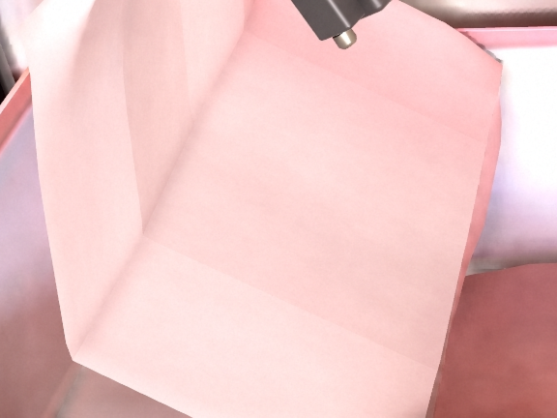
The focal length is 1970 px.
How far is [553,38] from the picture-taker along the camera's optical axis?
779 mm

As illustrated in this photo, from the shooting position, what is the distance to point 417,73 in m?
0.748

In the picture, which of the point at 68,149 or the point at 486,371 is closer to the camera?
the point at 68,149

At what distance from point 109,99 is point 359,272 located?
0.368 ft

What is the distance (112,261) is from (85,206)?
0.029 meters

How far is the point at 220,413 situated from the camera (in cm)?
55.2

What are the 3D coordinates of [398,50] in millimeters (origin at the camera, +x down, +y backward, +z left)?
(-61, -755, -46)

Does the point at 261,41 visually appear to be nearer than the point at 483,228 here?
Yes

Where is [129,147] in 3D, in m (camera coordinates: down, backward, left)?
(-0.018, -0.581, 0.044)

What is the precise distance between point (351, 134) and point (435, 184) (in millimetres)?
34

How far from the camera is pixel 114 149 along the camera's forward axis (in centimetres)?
57.0

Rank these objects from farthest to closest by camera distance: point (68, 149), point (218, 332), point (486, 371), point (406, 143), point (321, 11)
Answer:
point (486, 371)
point (406, 143)
point (218, 332)
point (68, 149)
point (321, 11)

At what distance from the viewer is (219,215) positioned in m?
0.624

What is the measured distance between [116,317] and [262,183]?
0.099m

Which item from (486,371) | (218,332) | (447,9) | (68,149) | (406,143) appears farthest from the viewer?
(447,9)

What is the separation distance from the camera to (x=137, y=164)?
59.2 cm

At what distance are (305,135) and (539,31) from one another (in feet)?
0.470

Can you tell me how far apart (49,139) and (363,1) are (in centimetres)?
12.6

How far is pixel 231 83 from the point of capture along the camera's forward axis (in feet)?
2.260

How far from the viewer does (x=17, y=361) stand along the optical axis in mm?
767

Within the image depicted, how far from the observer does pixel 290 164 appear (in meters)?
0.663

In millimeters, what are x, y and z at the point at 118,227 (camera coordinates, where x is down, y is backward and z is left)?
(6, -577, 47)

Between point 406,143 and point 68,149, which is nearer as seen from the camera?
point 68,149
